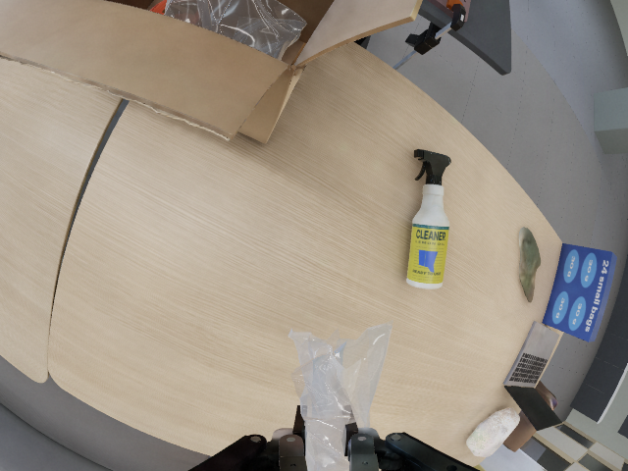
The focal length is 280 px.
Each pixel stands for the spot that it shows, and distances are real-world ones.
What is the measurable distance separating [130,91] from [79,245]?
0.426 metres

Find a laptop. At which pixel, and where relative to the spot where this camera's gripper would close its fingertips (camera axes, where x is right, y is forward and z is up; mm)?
(532, 400), offset (735, 459, -437)

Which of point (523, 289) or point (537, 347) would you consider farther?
point (537, 347)

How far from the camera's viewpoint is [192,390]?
0.441 m

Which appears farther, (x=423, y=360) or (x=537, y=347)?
(x=537, y=347)

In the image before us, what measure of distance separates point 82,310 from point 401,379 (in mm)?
669

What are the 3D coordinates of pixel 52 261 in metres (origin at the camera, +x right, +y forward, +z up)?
(-0.475, 0.349, -0.047)

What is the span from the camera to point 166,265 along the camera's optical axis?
409mm

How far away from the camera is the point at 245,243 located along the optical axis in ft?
1.436

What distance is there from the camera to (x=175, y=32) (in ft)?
0.440

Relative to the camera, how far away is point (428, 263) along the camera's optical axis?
453 millimetres

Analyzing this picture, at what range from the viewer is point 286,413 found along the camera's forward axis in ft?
1.616

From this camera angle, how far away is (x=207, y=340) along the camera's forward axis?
439 millimetres

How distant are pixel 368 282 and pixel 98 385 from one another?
58.8 cm

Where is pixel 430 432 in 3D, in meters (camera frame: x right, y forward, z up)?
(0.332, 0.614, -0.562)

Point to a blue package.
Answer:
(571, 292)

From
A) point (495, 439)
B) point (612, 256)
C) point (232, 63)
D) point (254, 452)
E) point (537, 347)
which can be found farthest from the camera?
point (537, 347)

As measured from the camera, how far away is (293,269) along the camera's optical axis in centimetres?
46.2

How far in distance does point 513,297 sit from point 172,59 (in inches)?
33.43
